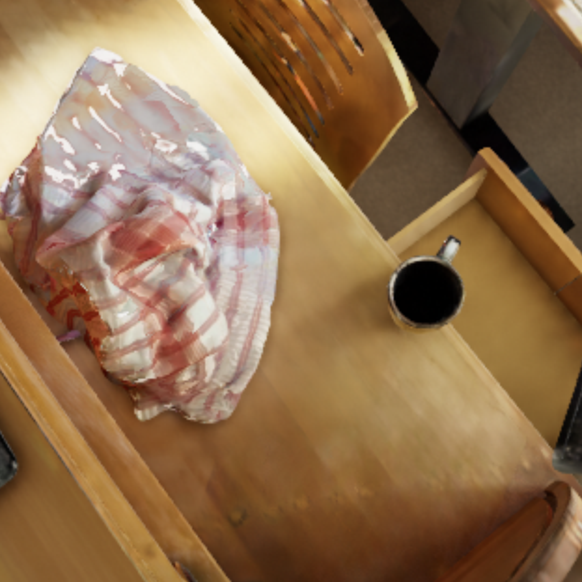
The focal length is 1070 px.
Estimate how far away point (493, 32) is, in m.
1.53
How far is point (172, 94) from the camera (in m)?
1.18
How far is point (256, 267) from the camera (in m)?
1.11
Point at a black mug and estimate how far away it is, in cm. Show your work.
Pixel: (424, 293)
Edges: (422, 255), (429, 331)
Span in the image = √((429 - 422)² + (331 - 255)²) = 76 px
True span ≈ 7.5 cm
Distance from the camera = focal length × true span / span in the image = 1070 × 7.5 / 76 = 105.6 cm
